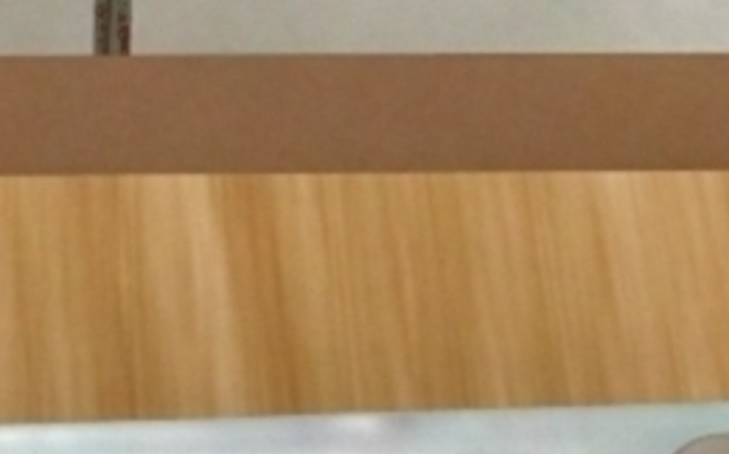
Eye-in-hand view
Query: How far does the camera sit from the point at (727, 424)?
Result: 33.9 centimetres.
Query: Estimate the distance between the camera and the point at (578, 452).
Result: 33.2 centimetres.
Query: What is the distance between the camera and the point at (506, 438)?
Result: 33.2 centimetres.
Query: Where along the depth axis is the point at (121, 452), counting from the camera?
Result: 32.3 centimetres.
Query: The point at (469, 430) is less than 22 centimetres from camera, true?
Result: Nope.
